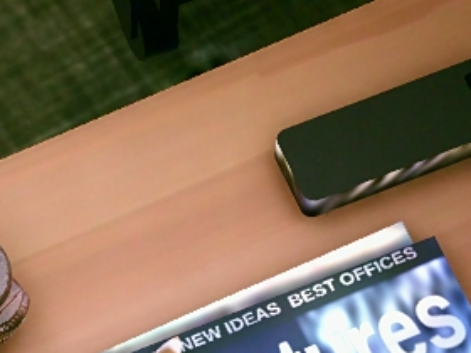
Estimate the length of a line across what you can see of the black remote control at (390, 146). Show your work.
Real size ≈ 4.6 cm
Opposite edges: (371, 96), (404, 182)
Size in the image = √((404 − 371)² + (182 − 96)²) = 92 px
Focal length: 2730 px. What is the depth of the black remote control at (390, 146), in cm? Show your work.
Depth = focal length × real size ÷ size in the image = 2730 × 4.6 ÷ 92 = 136.5 cm
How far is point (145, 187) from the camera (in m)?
1.337
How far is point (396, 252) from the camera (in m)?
1.304
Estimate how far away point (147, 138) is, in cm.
134.9
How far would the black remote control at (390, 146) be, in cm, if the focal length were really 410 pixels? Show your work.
Depth = focal length × real size ÷ size in the image = 410 × 4.6 ÷ 92 = 20.5 cm
